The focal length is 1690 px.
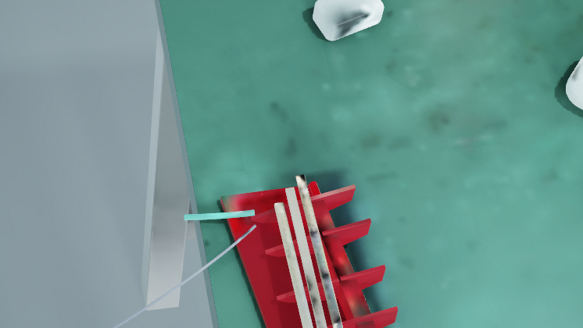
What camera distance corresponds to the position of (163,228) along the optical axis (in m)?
1.845

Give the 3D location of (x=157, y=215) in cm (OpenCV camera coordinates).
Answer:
(-14.5, 5.6, 182.0)

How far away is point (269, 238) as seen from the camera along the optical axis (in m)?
1.197

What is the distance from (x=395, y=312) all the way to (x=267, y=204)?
13.3cm

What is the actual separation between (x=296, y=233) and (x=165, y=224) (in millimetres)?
682

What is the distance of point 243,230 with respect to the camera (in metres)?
1.198

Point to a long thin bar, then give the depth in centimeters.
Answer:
(314, 236), 116.8 centimeters

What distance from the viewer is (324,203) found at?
3.899 feet

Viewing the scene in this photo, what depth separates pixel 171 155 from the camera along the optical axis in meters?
1.723

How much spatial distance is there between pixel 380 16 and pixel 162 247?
64.2cm

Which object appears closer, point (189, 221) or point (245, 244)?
point (245, 244)

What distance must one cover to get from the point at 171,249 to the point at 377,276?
75.0 centimetres

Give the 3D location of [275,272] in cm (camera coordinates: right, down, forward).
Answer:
(-1.1, 7.6, 118.3)

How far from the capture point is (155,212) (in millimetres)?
1812

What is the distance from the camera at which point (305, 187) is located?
1.189 metres

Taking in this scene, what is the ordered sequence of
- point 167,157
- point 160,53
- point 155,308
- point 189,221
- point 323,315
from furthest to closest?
point 155,308
point 189,221
point 167,157
point 160,53
point 323,315

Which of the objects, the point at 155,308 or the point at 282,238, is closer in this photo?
the point at 282,238

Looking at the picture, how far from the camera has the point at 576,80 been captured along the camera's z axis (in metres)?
1.282
